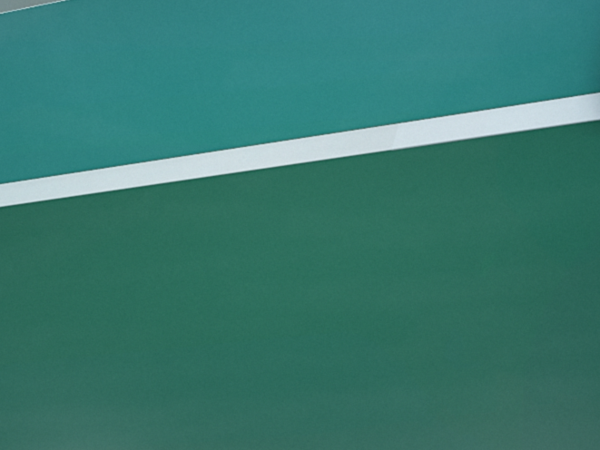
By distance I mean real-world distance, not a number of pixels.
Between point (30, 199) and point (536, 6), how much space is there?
520mm

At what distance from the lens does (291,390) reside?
0.976 m

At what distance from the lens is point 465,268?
102.2 centimetres

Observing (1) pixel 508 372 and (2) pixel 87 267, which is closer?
(1) pixel 508 372

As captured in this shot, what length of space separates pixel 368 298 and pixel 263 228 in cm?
15.7

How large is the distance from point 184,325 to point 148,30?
1.850 ft

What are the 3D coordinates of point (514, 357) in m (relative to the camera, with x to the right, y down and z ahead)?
(0.145, 0.090, 0.927)

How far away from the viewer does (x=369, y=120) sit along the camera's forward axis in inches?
48.67

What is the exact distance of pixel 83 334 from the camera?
1.117m

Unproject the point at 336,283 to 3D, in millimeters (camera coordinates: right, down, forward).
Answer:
(28, 45, 1059)

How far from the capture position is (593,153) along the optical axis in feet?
3.556

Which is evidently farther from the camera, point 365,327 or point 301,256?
point 301,256

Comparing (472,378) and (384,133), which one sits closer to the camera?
(472,378)

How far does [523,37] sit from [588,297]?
0.385 metres

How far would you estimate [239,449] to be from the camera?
0.945 metres

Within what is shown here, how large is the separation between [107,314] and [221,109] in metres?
0.298

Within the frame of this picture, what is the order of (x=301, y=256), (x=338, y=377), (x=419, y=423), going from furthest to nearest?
1. (x=301, y=256)
2. (x=338, y=377)
3. (x=419, y=423)

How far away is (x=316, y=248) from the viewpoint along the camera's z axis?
1.106 metres

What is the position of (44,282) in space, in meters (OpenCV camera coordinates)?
(-0.224, 0.050, 1.199)

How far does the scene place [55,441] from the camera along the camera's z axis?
1019mm

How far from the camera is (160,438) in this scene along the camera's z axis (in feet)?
3.221

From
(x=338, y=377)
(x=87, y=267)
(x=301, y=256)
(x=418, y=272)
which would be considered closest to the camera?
(x=338, y=377)

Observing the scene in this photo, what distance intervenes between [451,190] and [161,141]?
348mm
